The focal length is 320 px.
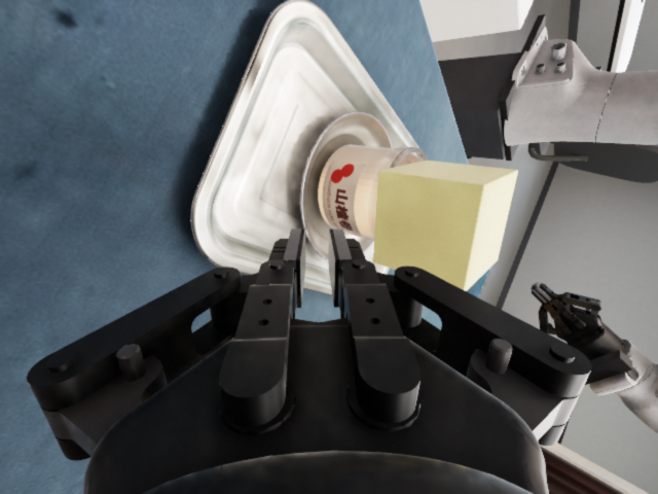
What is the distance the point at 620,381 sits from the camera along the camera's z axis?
54.3 centimetres

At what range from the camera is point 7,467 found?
0.546 ft

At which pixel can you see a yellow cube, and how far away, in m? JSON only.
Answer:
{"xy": [441, 212], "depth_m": 0.197}

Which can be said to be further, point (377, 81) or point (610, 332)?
point (610, 332)

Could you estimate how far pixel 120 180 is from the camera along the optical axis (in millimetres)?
170

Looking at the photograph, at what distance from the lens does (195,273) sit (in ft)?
0.711

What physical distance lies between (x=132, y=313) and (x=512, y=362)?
0.102 metres

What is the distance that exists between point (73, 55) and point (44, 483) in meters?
0.228

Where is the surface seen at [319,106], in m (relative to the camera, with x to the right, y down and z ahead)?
(-0.008, -0.113, 0.256)

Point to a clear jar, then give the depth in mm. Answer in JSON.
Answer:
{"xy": [337, 186], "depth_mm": 256}

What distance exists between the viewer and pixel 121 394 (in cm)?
7.3

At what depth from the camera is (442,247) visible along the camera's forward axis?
20.3cm

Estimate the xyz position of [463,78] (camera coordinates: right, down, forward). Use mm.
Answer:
(273, -342, 650)

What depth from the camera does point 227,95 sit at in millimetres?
201

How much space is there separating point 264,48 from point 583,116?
1.922 ft

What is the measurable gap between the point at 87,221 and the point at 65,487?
16.2cm

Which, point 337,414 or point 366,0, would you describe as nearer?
point 337,414

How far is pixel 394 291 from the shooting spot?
111mm

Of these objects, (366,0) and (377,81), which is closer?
(366,0)
